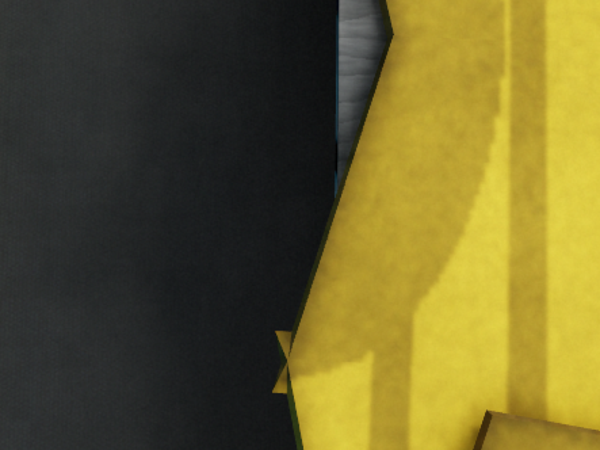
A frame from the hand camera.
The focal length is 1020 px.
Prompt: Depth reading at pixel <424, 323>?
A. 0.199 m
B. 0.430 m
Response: A

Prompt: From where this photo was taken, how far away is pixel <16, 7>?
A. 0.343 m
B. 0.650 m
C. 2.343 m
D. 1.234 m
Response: A

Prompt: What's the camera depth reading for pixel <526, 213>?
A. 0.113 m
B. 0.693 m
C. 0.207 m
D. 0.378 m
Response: C

